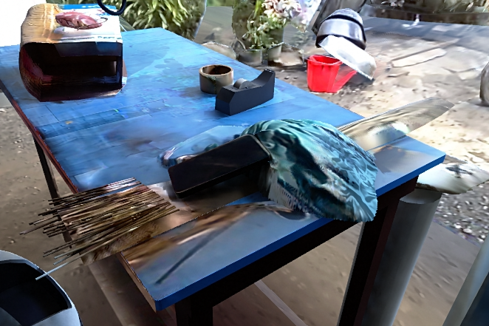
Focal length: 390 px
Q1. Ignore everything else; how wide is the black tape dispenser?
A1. 7.1 cm

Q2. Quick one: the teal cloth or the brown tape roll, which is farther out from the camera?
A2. The brown tape roll

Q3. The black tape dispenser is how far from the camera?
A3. 86.3 cm

